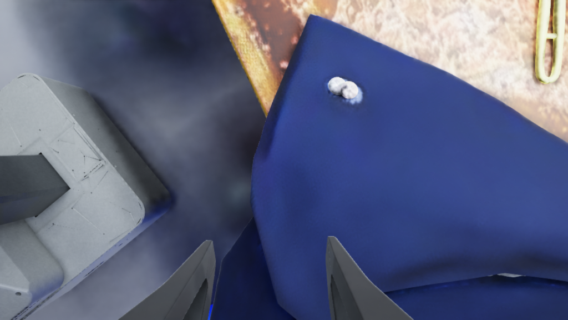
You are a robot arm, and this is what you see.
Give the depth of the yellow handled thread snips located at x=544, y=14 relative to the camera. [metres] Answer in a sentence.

The distance from the camera to the yellow handled thread snips located at x=544, y=14 is 0.275 m.

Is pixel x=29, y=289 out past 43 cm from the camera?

yes

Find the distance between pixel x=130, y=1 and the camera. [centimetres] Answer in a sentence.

Seen from the camera, pixel x=130, y=1 lies at a depth of 104.3 cm.

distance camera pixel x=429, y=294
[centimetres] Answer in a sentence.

From where the picture was taken, pixel x=429, y=294 is about 27.9 cm away.

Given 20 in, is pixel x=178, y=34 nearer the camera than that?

no

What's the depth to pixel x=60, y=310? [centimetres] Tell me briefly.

From the lens, pixel x=60, y=310 is about 108.4 cm away.

